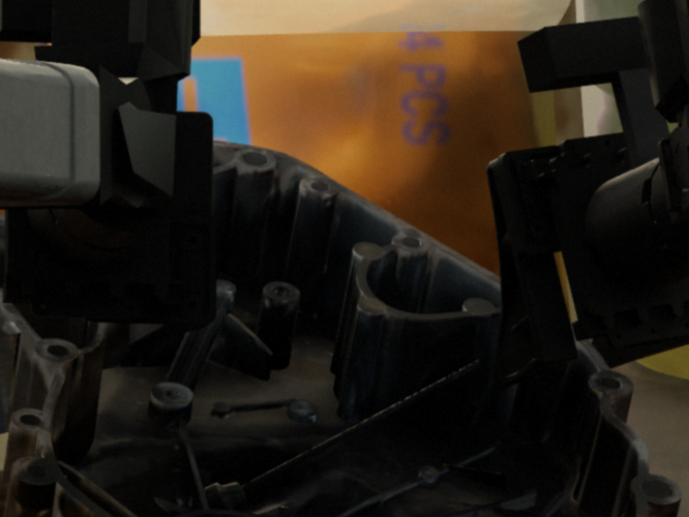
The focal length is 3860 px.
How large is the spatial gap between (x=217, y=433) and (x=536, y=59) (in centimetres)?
24.7

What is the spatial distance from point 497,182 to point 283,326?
0.167 m

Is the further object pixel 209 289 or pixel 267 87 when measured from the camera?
pixel 267 87

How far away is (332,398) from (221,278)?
10.4 centimetres

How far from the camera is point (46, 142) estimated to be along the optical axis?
152.0cm

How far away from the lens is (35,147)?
1512 mm

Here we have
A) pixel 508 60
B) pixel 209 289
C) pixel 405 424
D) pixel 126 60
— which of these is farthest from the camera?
pixel 508 60

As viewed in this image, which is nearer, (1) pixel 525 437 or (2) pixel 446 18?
(1) pixel 525 437

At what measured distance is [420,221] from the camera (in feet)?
7.612

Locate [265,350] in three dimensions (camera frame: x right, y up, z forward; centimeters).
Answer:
(-3.9, -4.6, 192.6)

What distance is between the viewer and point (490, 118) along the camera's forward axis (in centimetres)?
228.6

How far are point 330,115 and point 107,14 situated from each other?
2.275ft

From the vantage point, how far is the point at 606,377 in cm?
185.3

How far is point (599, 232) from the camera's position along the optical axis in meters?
1.800

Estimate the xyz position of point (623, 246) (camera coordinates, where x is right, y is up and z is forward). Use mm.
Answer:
(129, 5, 1788)

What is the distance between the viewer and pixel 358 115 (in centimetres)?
231.7

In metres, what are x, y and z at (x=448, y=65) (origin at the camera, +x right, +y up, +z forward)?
(0.062, 0.114, 2.287)

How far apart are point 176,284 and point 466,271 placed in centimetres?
22.2

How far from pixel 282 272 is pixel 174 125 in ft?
1.310

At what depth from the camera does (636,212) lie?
177.3 centimetres

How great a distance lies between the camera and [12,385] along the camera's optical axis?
1.825m

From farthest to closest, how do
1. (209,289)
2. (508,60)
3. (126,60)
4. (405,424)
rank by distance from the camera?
(508,60)
(405,424)
(209,289)
(126,60)
